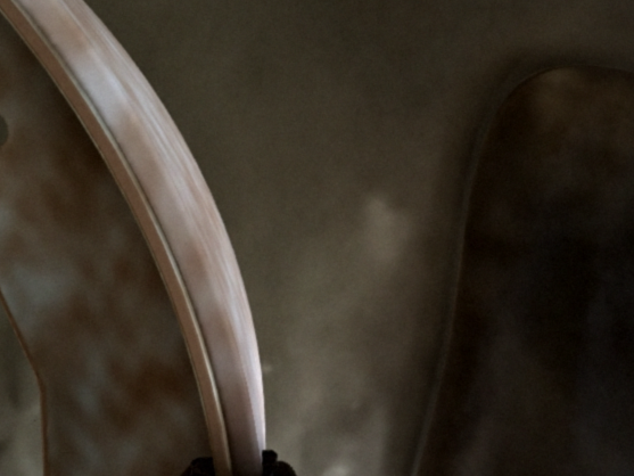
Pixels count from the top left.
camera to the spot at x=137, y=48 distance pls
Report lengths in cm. 15.9
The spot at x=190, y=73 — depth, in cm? 15.9
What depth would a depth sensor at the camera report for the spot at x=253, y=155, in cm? 16.0
